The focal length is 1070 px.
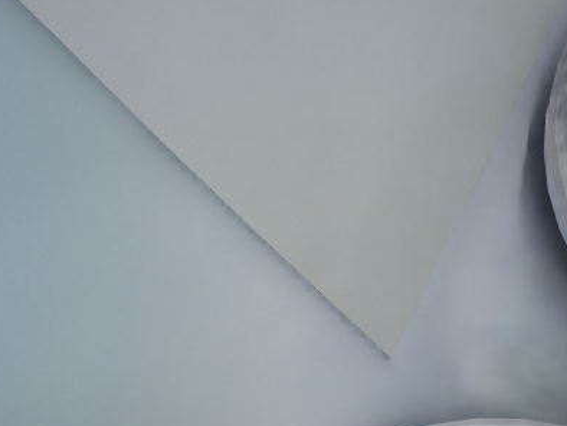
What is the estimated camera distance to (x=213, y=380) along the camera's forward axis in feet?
0.58

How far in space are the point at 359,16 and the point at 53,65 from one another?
5.4cm

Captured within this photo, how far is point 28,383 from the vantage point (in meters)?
0.17

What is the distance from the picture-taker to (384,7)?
0.19 metres

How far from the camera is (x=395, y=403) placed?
17.5 centimetres

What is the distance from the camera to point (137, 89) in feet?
0.60

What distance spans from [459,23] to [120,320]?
0.08 metres

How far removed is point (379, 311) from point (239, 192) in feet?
0.10

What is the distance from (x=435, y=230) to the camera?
0.18 meters

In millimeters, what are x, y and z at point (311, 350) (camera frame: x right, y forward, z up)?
(5, 177, -23)

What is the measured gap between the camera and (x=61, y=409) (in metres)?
0.17

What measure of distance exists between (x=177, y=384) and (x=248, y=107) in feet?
0.16

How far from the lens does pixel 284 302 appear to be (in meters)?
0.18

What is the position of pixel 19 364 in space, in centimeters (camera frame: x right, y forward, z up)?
(-4.4, 17.5, -2.5)

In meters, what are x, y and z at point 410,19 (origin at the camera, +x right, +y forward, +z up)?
(0.022, 0.188, 0.033)

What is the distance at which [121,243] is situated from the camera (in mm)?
181
